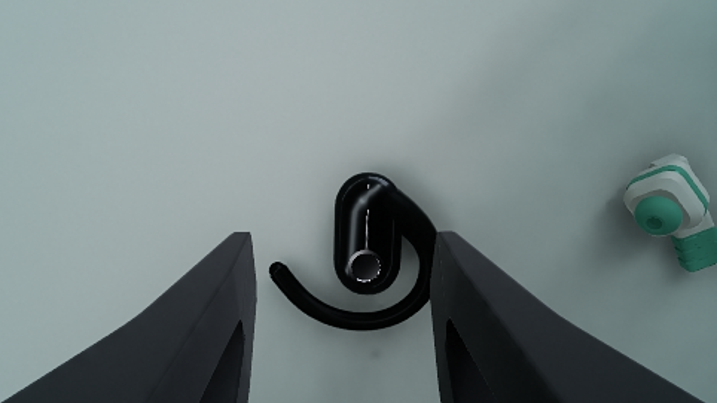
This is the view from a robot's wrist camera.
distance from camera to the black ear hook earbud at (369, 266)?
The camera is 5.5 inches from the black ear hook earbud at (369, 266).
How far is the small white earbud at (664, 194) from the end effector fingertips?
My estimate: 2.9 inches.
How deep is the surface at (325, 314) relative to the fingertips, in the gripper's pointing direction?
Estimated 1.1 inches.
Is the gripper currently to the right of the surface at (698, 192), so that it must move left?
no
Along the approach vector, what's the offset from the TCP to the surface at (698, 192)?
1.0 inches ahead.
